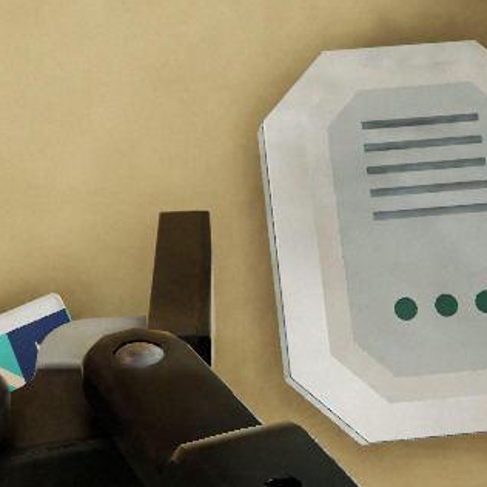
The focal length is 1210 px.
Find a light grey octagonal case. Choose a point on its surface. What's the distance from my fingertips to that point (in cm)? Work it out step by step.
Where the fingertips would meet: pixel (415, 264), depth ≈ 17.1 cm
Light grey octagonal case: pixel (378, 316), depth ≈ 17.6 cm
Ahead = object depth - fingertip depth = 17.6 - 17.1 = 0.5 cm
Right of the fingertips ≈ -0.5 cm
Down from the fingertips ≈ 0.8 cm
Distance = sqrt(ahead^2 + right^2 + down^2) = sqrt(0.5^2 + (-0.5)^2 + 0.8^2) = 1.1 cm
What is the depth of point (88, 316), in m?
0.195
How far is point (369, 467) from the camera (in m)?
0.191
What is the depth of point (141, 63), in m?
0.206
